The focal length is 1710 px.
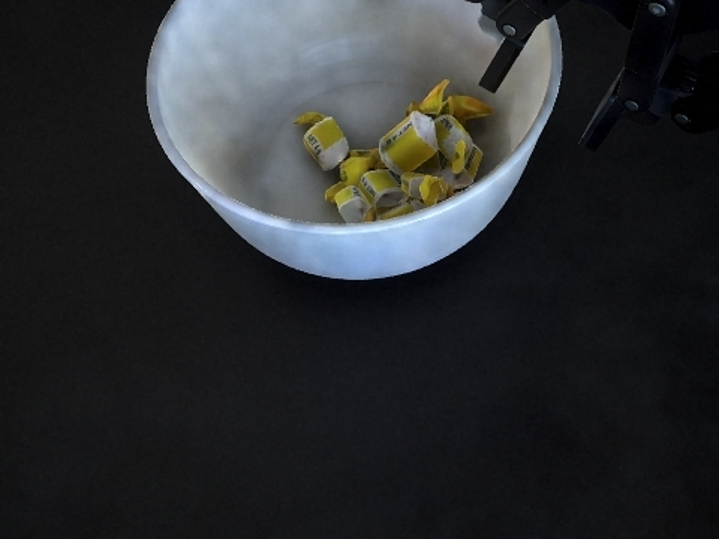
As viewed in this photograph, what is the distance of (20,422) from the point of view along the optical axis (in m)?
0.671

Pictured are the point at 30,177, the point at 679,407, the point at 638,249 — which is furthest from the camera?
the point at 30,177

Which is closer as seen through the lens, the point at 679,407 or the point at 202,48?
the point at 679,407

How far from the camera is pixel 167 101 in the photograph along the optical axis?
0.664 m

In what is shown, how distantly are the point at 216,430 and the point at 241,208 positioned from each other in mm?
95

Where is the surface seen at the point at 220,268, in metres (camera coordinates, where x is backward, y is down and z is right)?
(-0.703, 0.000, -0.057)

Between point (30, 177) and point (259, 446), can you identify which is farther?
point (30, 177)

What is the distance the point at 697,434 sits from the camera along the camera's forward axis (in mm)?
639

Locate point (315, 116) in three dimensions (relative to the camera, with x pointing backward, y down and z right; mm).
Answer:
(-724, -65, -19)

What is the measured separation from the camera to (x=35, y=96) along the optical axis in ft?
2.511

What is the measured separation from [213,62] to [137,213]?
0.239 feet

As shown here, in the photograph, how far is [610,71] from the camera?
2.429 ft

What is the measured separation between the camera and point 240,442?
0.657 m

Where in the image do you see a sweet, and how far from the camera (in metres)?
(451, 145), 0.689 metres

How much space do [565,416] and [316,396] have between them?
0.096 meters

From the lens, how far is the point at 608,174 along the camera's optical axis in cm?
71.0

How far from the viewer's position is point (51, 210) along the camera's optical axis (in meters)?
0.729

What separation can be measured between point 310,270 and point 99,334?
95 mm
